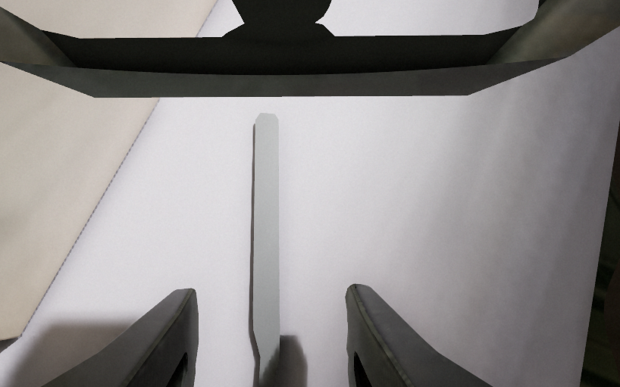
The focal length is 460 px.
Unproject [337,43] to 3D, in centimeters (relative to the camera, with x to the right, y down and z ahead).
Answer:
(0.1, -0.8, 2.4)

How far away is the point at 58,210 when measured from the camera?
127mm

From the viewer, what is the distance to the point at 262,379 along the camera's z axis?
0.138m

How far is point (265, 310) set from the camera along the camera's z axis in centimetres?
14.2

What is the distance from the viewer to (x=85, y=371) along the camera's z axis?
0.067 m

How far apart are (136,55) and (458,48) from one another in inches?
0.68

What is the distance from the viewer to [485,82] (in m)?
0.020

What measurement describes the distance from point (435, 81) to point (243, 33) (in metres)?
0.010

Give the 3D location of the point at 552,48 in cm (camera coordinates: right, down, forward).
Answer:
(1.0, -0.6, 1.8)

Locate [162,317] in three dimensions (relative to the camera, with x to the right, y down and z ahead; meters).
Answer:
(-0.028, 0.023, 0.089)

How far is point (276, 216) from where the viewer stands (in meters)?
0.149

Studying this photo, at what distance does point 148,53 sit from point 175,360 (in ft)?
0.250

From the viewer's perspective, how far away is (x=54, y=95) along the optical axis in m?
0.102

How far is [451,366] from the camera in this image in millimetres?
72

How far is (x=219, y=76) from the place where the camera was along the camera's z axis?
0.017 metres

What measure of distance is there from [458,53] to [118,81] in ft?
0.057
